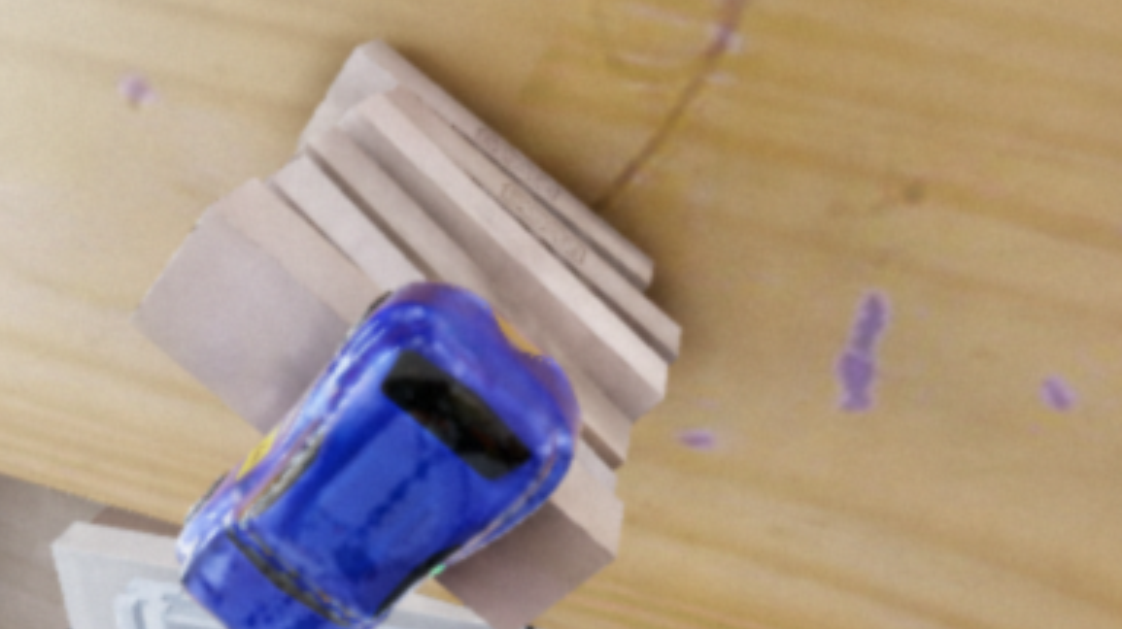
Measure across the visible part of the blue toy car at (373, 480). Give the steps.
Actual size ≈ 3.0 cm
Endpoints: (291, 408), (462, 558)
Size in the image = sqrt((462 - 291)^2 + (558 - 408)^2) = 227 px
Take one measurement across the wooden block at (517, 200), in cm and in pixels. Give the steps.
Actual size ≈ 7.6 cm
Endpoints: (394, 84), (678, 351)
Size in the image = sqrt((678 - 394)^2 + (351 - 84)^2) = 390 px
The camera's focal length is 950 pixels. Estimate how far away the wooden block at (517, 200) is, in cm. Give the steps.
Depth = focal length * actual size / size in the image = 950 * 7.6 / 390 = 18.5 cm
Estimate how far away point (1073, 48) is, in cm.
17.1
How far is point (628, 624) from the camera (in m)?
0.253
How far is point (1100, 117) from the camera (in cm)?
17.5
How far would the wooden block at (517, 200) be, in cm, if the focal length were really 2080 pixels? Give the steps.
Depth = focal length * actual size / size in the image = 2080 * 7.6 / 390 = 40.5 cm
